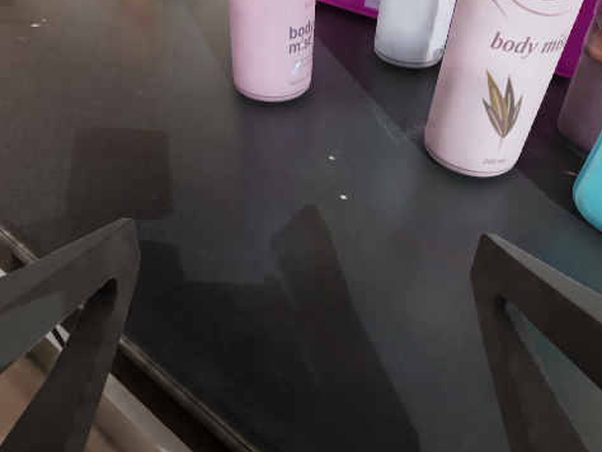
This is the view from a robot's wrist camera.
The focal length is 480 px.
[request] Now find how far the surface at 436,39 is from the surface at 226,98.
[reply] approx 15.2 cm
[request] Figure out whether the surface at 372,367 or the surface at 45,424 is nearer the camera.
[reply] The nearer one is the surface at 45,424.
[request] How far off is the surface at 10,210 from whoever took this picture?
[reply] I'd estimate 22.6 cm.
[request] distance from the surface at 10,210 to the surface at 29,113?
[reply] 8.5 cm
[request] Tell me how far into the scene the surface at 29,113 sits, measured from the camera.
[reply] About 28.0 cm.
[request] distance from camera to the surface at 36,442?
[reply] That's 9.5 cm.
